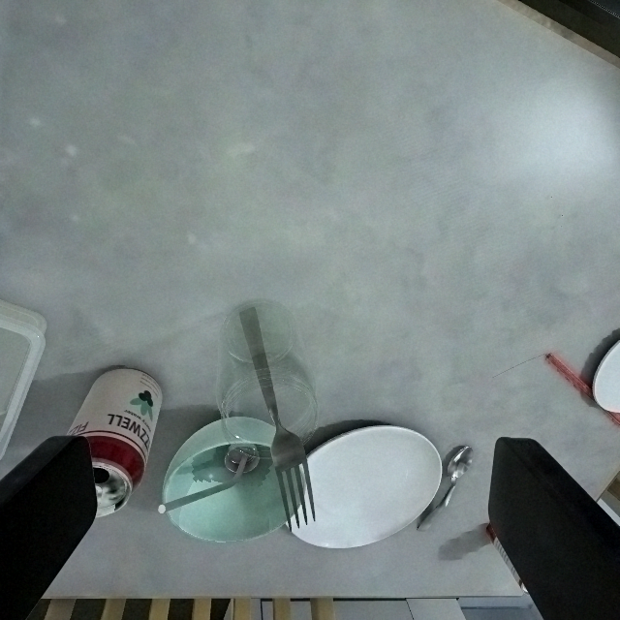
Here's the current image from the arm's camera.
Input: From where the camera is, is the fork seen at column 288, row 451 the more distant one compared to the red stick seen at column 579, row 382? (Y/N)
Output: N
Input: distance from camera to the spoon seen at column 460, row 463, in centimetres?
Output: 52.5
Input: Give the 3D distance separating the silver utensil seen at column 234, row 464 and the spoon seen at column 460, row 463. Give it in centimetres.
Output: 29.7
Input: Please compute the straight-line distance between the fork seen at column 288, row 451 and pixel column 471, row 29. Give it in centimetres.
Output: 35.7
Input: Taking pixel column 60, row 129 as the reference, how far behind it is the silver utensil seen at column 234, row 464 in depth, in centimetres?
Output: 15.3
Input: Give an estimate of the distance between pixel column 543, row 410 and the red stick seen at column 579, row 382. Give it in centimetres.
Output: 5.6
Input: what is distance between pixel column 383, row 567 and pixel column 352, row 109
Give it in centimetres.
Output: 61.8
Input: How far away from the viewer does pixel column 352, row 109 sit, in centimetres?
Output: 32.4
